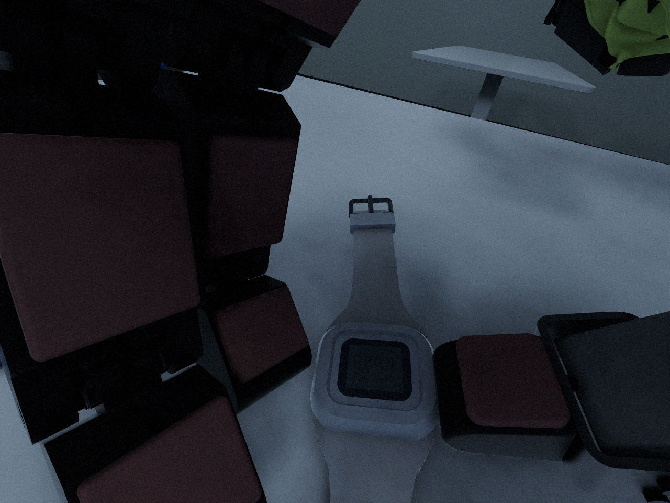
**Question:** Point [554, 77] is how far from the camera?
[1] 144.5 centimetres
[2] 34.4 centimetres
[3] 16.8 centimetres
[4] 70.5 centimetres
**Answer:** [1]

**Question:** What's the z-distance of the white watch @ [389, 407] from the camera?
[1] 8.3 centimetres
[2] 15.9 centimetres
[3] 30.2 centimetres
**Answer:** [1]

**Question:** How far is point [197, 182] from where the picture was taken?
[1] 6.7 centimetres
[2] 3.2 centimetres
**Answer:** [1]

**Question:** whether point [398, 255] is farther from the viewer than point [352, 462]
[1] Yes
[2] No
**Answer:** [1]

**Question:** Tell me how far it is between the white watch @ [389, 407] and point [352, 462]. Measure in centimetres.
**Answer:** 1.6 centimetres

